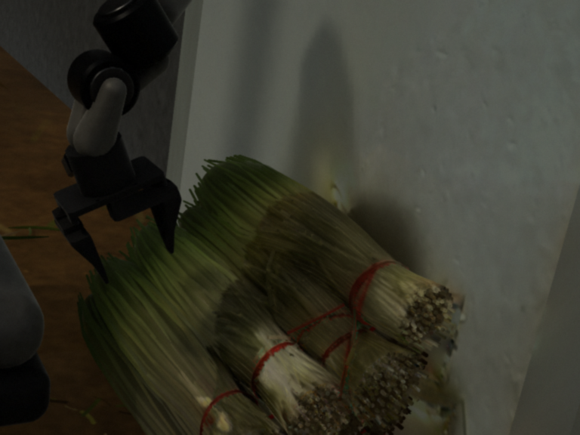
how far away is the spot at pixel (228, 277) from the camera in this shot
A: 40.6 inches B: 84.5 inches
Answer: A
Tell me by how much the spot at pixel (158, 89) is farther from the camera than the spot at pixel (198, 242).
A: 8.4 inches B: 17.3 inches C: 73.0 inches D: 35.6 inches
Answer: D
I need to know which of the spot at pixel (257, 191) and the spot at pixel (120, 31) is farther from the camera.
A: the spot at pixel (120, 31) B: the spot at pixel (257, 191)
Answer: B
For this image, determine the depth of the spot at pixel (263, 430).
A: 32.3 inches B: 68.0 inches C: 15.3 inches D: 7.3 inches
Answer: A
Does the gap between the lens and the spot at pixel (345, 247) exceed 90 inches?
A: No B: Yes
Answer: A
